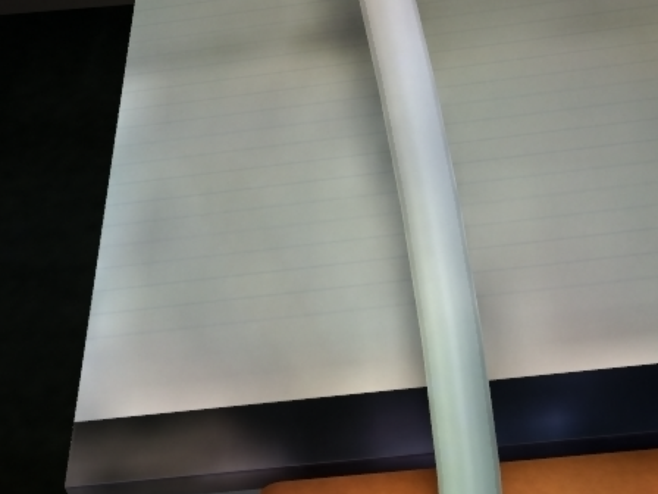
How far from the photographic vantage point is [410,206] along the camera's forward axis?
245mm

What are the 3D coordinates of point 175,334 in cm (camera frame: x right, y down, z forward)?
(-3.1, 1.7, 29.0)

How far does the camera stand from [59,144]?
1.22m

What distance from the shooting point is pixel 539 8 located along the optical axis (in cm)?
34.3

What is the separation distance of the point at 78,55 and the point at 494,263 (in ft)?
3.47

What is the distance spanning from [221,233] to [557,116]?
0.08m

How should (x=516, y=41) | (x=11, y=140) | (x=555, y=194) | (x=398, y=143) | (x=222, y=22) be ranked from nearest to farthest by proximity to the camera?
(x=398, y=143), (x=555, y=194), (x=516, y=41), (x=222, y=22), (x=11, y=140)

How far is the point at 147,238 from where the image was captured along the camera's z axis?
0.31 meters

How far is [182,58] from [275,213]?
62 millimetres

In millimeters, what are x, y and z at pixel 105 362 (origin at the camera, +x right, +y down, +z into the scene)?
(-44, 23, 287)

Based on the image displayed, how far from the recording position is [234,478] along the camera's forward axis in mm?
265

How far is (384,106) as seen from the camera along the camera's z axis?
25.6 cm

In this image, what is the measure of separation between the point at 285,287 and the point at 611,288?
64 millimetres

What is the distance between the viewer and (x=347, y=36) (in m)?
0.35

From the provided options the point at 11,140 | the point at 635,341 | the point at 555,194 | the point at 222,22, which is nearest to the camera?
the point at 635,341

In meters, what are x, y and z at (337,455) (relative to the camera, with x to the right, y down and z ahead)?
(0.001, 0.038, 0.263)

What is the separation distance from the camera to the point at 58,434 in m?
1.00

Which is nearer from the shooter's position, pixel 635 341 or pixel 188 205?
pixel 635 341

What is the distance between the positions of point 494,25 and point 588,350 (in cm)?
10.1

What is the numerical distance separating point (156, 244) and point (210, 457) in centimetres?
5.9

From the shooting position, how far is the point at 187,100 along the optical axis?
0.34m

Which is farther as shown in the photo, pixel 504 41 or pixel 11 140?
pixel 11 140

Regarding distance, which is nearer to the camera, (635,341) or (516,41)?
(635,341)
